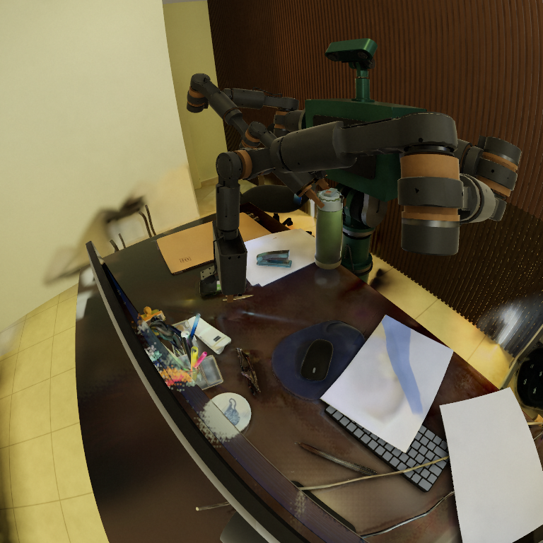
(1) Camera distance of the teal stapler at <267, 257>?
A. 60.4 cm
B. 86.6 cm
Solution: B
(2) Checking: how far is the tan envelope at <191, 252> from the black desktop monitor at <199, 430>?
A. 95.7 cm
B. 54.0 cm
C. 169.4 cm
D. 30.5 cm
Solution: A
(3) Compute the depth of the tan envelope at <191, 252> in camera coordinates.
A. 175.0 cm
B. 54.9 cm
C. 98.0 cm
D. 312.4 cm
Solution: C
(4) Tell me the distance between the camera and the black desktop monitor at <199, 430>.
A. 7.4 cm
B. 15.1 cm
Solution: A
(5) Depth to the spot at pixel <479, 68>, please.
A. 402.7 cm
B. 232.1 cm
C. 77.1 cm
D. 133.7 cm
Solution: C
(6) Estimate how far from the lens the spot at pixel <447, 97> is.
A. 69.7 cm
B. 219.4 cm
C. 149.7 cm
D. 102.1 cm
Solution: D
